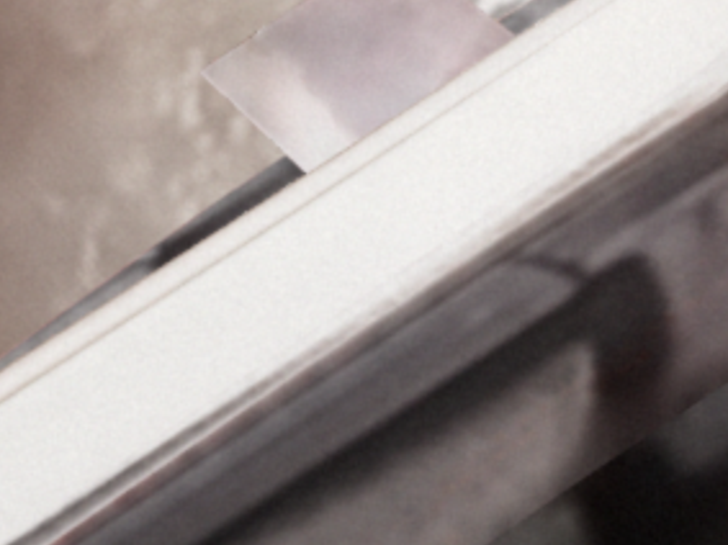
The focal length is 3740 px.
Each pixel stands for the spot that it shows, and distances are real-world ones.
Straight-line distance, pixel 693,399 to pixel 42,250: 0.7 m.
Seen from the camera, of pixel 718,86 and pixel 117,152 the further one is pixel 117,152.
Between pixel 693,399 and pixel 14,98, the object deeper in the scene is pixel 14,98.
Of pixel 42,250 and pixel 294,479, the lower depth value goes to pixel 294,479.
